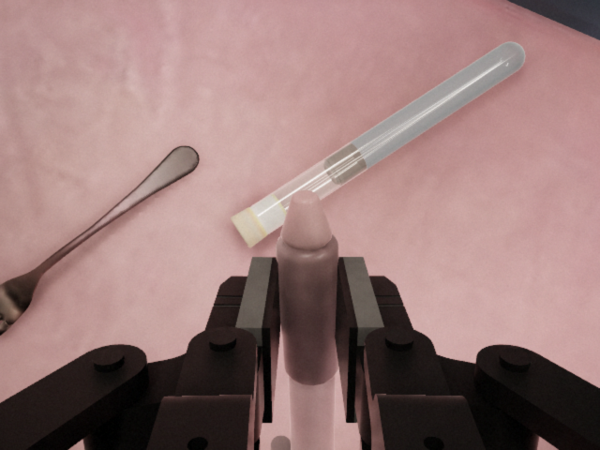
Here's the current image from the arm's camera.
**Estimate depth: the pen at (299, 253).**
0.126 m

**Please give distance of the fork at (23, 286) from the pen at (299, 253).**
0.250 m

**Straight-line distance, the tube at (361, 157) to the spot at pixel (363, 369)?**
0.232 m

**Tell me the distance between the spot at pixel (301, 309) and the spot at pixel (554, 413).**
0.065 m

**quick q: the spot at pixel (66, 246) under 0.1 m from the cam? (yes/no)**
No

**Between the spot at pixel (66, 246) and the spot at pixel (241, 369), how far is it?**
0.259 m

